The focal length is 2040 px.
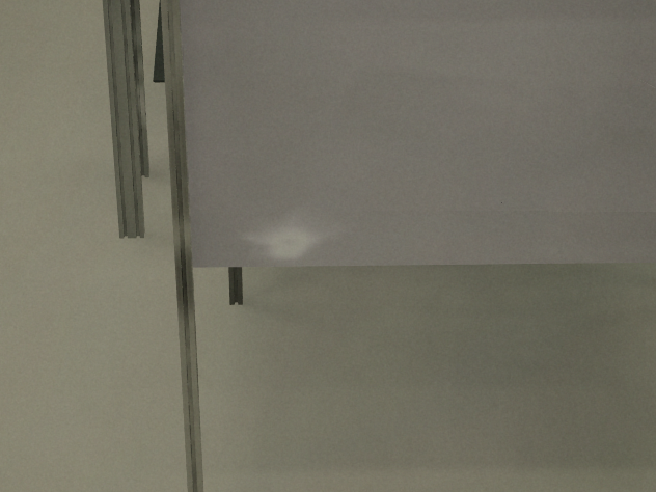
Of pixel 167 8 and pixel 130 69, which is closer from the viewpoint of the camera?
pixel 167 8

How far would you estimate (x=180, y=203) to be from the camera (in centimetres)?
356.3

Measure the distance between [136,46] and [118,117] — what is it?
0.260 m

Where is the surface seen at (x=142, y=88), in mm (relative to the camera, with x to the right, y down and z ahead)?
(-451, -382, 4961)

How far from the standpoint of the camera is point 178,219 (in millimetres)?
3572

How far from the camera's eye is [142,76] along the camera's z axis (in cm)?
494.0

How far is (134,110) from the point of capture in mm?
4696

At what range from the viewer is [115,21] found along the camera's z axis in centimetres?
455.4

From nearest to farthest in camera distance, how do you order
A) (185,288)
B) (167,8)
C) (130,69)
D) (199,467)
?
1. (167,8)
2. (185,288)
3. (199,467)
4. (130,69)

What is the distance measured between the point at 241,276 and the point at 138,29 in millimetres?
670

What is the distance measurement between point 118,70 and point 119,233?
459 millimetres

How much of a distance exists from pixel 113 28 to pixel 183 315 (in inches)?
42.60

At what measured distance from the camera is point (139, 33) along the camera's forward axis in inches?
191.69

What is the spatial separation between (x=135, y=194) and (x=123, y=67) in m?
0.358

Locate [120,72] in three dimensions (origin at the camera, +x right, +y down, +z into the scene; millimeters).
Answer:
(-470, -395, 4633)

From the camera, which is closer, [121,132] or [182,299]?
[182,299]

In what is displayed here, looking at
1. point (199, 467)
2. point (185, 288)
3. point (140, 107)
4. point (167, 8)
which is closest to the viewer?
point (167, 8)

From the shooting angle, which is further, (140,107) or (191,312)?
(140,107)

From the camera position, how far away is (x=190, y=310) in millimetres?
3694

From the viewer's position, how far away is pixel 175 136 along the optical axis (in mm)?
3479

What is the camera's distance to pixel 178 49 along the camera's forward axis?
3.365 metres

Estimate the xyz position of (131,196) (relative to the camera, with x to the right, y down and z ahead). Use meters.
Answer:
(-0.467, -0.117, 4.840)

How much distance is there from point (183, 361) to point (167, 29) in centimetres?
70.8
